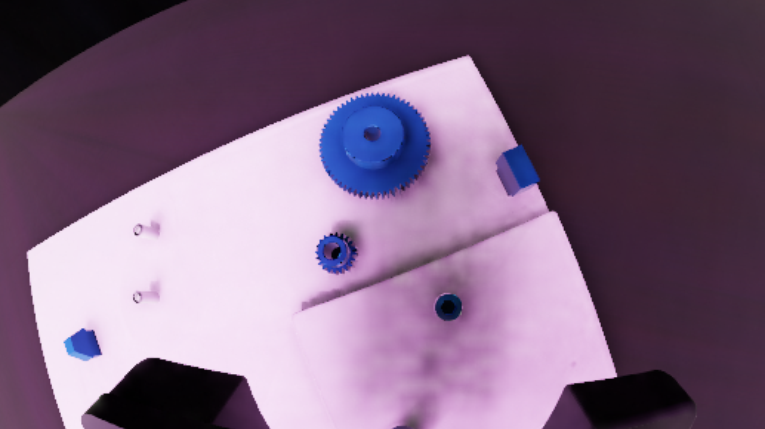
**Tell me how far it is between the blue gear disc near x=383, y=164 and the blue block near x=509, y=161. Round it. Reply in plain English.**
I'd say 7 centimetres.

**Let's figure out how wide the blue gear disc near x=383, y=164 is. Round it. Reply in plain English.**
About 6 centimetres, judging by the image.

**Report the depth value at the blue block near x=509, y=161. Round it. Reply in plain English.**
The blue block near x=509, y=161 sits about 18 centimetres away.

